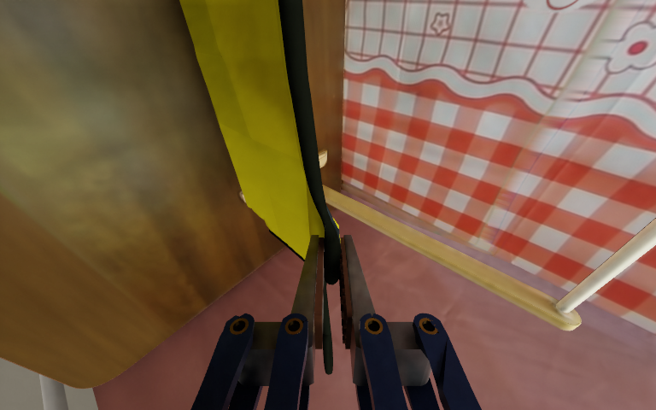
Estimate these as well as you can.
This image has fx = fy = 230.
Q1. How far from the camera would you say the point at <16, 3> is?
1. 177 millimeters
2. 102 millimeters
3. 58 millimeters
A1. 1.

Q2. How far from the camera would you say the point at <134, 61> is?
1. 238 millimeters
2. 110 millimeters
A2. 1.

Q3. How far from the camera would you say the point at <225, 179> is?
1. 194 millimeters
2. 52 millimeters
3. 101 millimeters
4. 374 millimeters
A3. 4.

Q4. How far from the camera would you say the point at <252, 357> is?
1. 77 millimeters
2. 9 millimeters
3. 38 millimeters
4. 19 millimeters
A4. 1.

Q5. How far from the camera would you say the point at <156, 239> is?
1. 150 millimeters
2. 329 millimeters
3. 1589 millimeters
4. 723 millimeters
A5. 2.

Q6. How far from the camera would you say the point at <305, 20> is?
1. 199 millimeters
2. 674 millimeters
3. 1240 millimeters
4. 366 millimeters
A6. 4.

